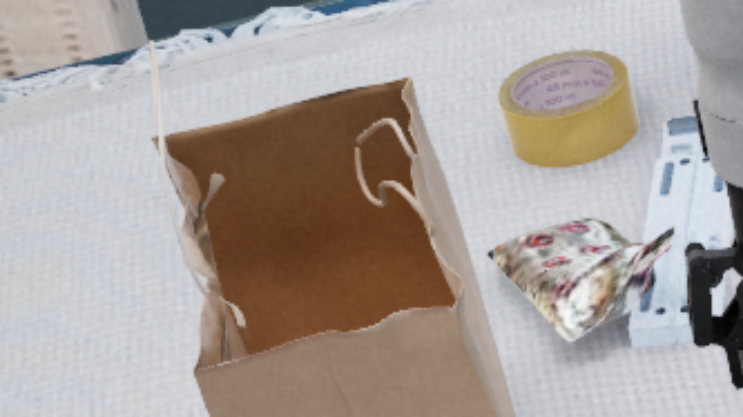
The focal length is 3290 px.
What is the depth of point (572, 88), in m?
2.558
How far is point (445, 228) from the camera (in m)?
2.082
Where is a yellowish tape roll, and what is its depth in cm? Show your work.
Location: (543, 101)
Opposite edges: (505, 124), (633, 92)
Size in pixels = √((633 - 505)² + (124 - 92)²) = 132 px
Physical size ≈ 10.0 cm
Distance from the camera = focal length × physical size / size in pixels = 3290 × 10.0 / 132 = 249.2 cm
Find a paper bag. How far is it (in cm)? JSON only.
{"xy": [380, 366], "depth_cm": 190.9}
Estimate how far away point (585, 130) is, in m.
2.479
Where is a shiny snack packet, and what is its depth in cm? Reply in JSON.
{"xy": [574, 297], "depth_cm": 227.1}
